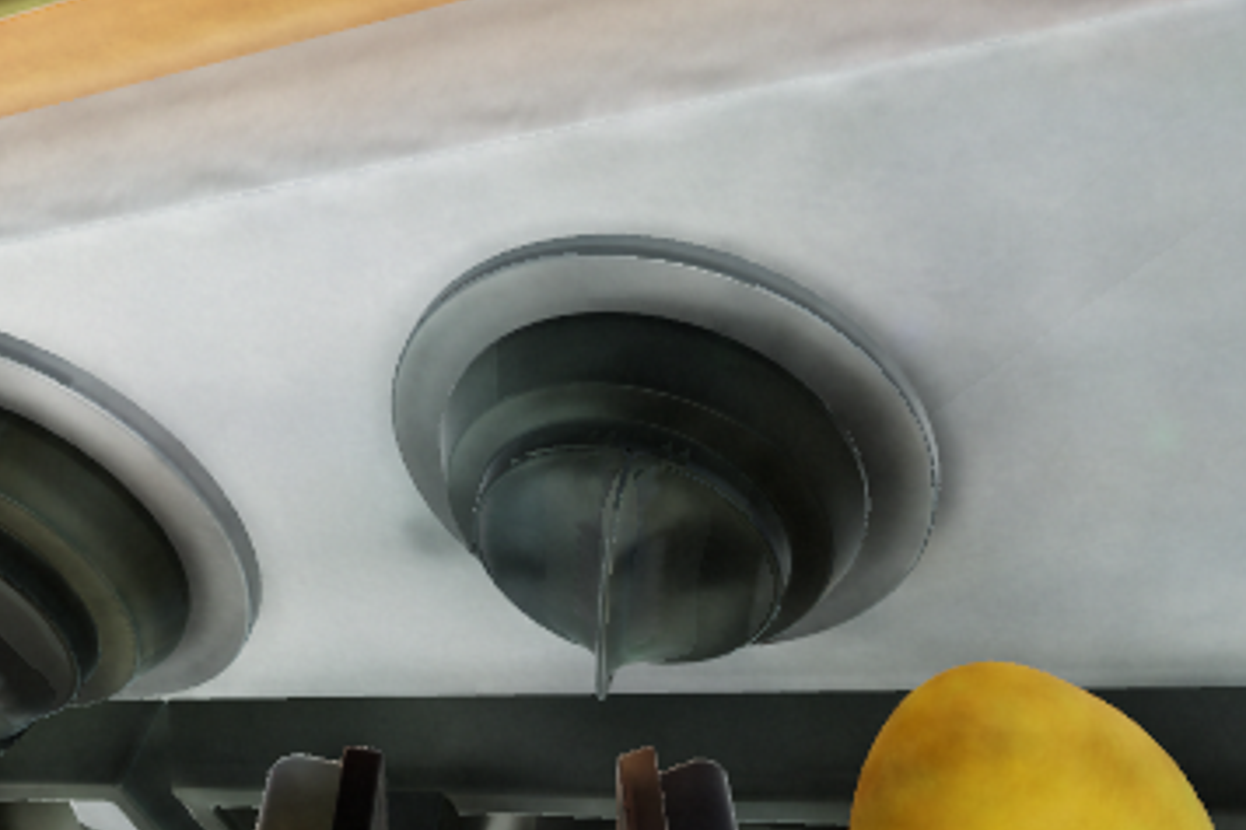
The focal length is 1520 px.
Width of the stove knob located at [631, 495] greater than 1.9 centimetres?
yes
